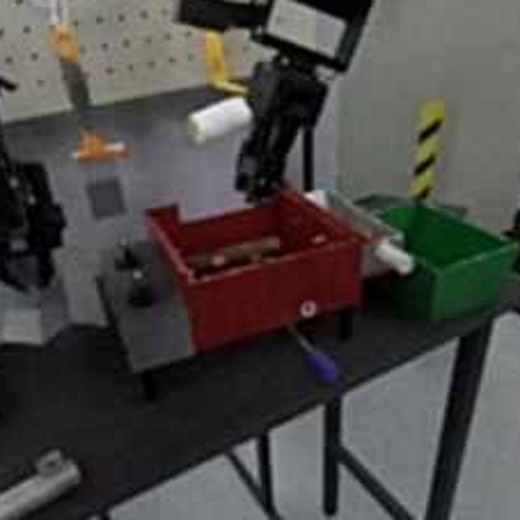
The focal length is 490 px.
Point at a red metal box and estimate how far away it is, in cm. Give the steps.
Position in the image: (241, 296)
Opposite edges: (116, 316), (366, 235)
Span in the image = sqrt((366 - 116)^2 + (316 - 235)^2) = 263 px
Real span: about 27.2 cm
Distance = focal length * real span / span in the image = 490 * 27.2 / 263 = 50.7 cm
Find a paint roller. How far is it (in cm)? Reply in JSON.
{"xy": [211, 117], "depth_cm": 63.9}
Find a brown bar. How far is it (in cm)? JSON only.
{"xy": [248, 253], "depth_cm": 61.2}
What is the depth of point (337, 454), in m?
1.156
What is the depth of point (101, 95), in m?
0.645
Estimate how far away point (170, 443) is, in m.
0.484
